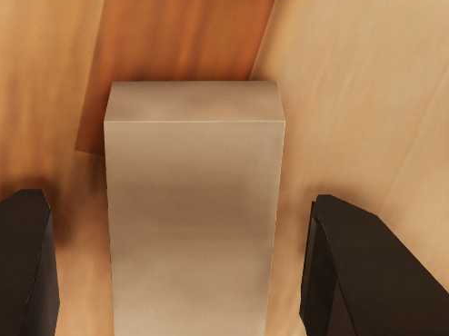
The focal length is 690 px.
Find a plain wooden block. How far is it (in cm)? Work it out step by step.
Pixel: (178, 274)
Opposite edges: (108, 211), (276, 211)
Apparent size = 276 - 108 = 168 px
Physical size: about 2.8 cm
Depth = focal length * physical size / apparent size = 690 * 2.8 / 168 = 11.5 cm
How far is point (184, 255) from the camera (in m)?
0.122
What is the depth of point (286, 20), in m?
0.117
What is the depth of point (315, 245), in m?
0.118
